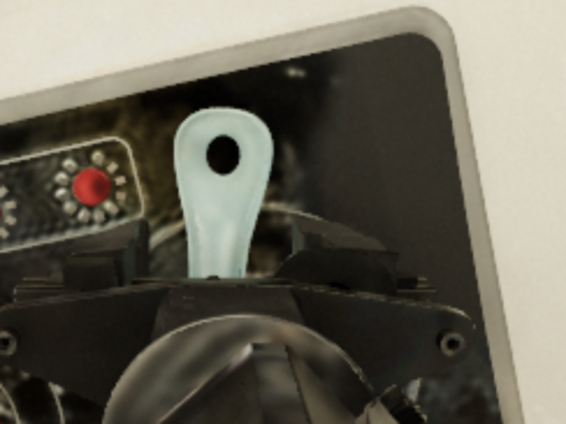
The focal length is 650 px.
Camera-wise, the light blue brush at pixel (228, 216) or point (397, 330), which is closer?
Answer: Point (397, 330) is closer to the camera.
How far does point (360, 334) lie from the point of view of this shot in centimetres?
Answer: Estimated at 13.7 cm.
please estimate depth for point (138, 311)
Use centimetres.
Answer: Maybe 13.1 cm.
